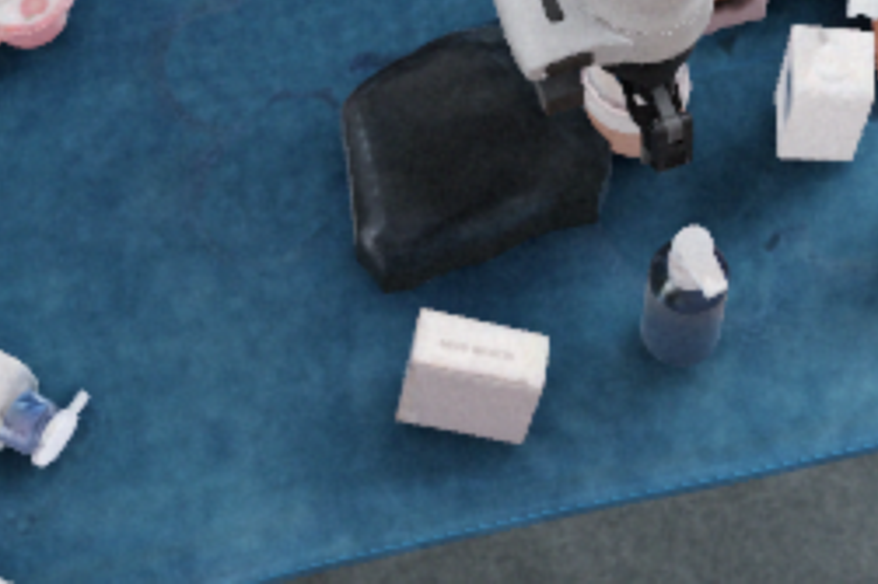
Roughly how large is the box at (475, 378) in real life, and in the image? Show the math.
True size ≈ 8.6 cm
Edge pixels: (406, 363), (541, 393)
Size in pixels = sqrt((541 - 406)^2 + (393 - 363)^2) = 138 px
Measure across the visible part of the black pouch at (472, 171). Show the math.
True size ≈ 15.0 cm
Edge pixels: (426, 45), (503, 254)
Size in pixels = sqrt((503 - 426)^2 + (254 - 45)^2) = 223 px
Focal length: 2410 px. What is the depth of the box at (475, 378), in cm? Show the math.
Distance = focal length * true size / size in pixels = 2410 * 8.6 / 138 = 150.2 cm
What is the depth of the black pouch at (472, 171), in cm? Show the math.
Distance = focal length * true size / size in pixels = 2410 * 15.0 / 223 = 162.1 cm
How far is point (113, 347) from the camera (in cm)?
157.4
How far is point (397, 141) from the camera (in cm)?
158.1
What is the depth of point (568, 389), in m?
1.582
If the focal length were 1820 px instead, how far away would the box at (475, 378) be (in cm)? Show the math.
Distance = focal length * true size / size in pixels = 1820 * 8.6 / 138 = 113.4 cm
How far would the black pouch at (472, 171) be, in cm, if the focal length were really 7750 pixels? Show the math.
Distance = focal length * true size / size in pixels = 7750 * 15.0 / 223 = 521.3 cm
